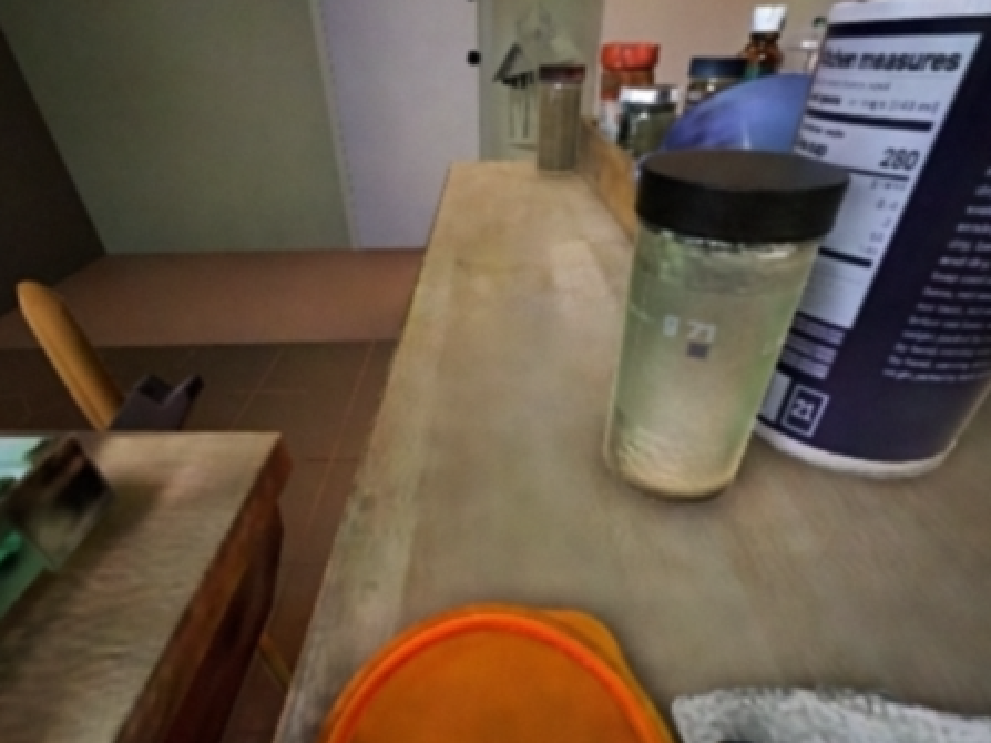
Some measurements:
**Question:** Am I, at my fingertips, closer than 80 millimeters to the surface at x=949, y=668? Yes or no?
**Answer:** No

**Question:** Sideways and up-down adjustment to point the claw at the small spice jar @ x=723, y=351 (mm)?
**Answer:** 62 millimeters right, 78 millimeters up

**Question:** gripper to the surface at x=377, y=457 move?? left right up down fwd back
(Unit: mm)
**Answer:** 44 millimeters left, 31 millimeters up, 90 millimeters forward

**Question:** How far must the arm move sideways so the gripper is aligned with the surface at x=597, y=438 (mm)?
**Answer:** 42 millimeters right

